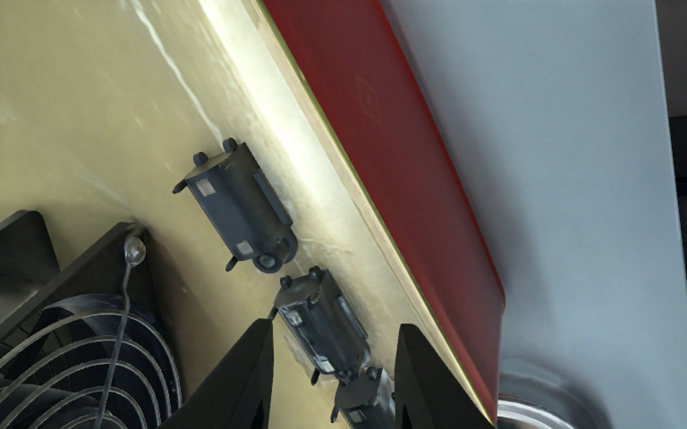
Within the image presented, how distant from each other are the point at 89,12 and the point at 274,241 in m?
0.07

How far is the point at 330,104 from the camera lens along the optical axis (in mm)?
133

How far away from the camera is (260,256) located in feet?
0.48

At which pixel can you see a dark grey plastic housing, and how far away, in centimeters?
[316,295], 14.7 centimeters

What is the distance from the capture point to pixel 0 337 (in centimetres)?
11.8

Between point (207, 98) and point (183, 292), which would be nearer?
point (207, 98)

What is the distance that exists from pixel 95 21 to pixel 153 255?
6.8 cm

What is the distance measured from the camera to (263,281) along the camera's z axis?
0.16 m

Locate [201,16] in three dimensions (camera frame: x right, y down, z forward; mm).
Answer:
(-33, -46, 129)

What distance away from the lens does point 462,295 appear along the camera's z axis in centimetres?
17.4

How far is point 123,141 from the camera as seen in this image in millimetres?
151

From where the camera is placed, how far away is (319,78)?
132mm

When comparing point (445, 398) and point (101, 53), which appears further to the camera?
point (101, 53)

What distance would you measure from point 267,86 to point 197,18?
0.02 m

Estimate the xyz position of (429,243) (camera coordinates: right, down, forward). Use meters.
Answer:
(0.025, 0.008, 0.162)

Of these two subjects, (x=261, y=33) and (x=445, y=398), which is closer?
(x=445, y=398)

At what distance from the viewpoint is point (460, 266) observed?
179 mm

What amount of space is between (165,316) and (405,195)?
0.09 metres
